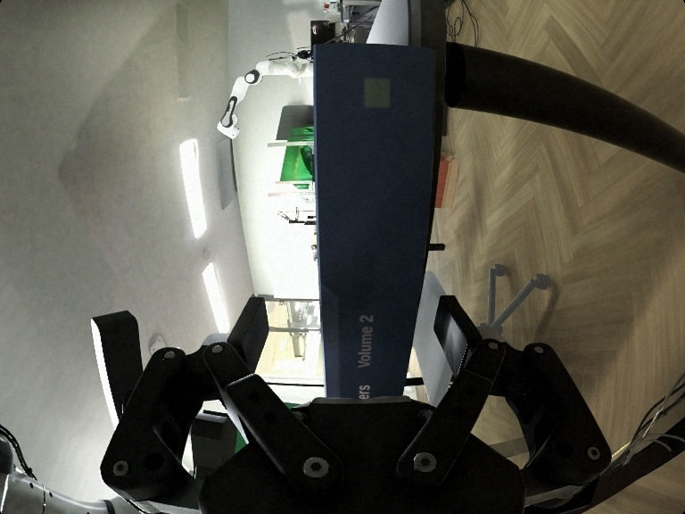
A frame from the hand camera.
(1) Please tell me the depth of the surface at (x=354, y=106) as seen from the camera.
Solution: 0.087 m
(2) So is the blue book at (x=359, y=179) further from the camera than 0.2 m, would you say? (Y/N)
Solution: N
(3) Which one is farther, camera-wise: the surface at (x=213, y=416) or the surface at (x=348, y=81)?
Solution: the surface at (x=213, y=416)
